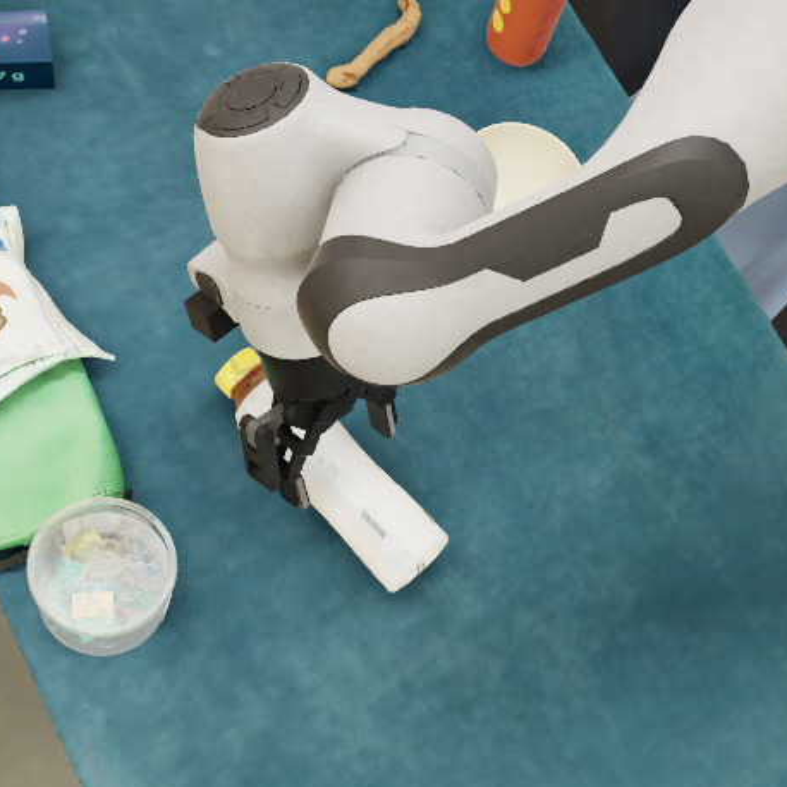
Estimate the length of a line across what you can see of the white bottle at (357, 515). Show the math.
Physical size ~ 5.9 cm
Edge pixels: (338, 534), (393, 481)
Size in pixels = sqrt((393 - 338)**2 + (534 - 481)**2) = 76 px
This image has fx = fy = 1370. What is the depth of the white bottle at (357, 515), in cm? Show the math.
Depth = focal length * physical size / size in pixels = 1370 * 5.9 / 76 = 106.4 cm
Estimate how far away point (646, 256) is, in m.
0.716
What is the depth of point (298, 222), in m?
0.816
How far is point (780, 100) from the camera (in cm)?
67.2
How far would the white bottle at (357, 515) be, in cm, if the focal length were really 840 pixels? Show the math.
Depth = focal length * physical size / size in pixels = 840 * 5.9 / 76 = 65.2 cm
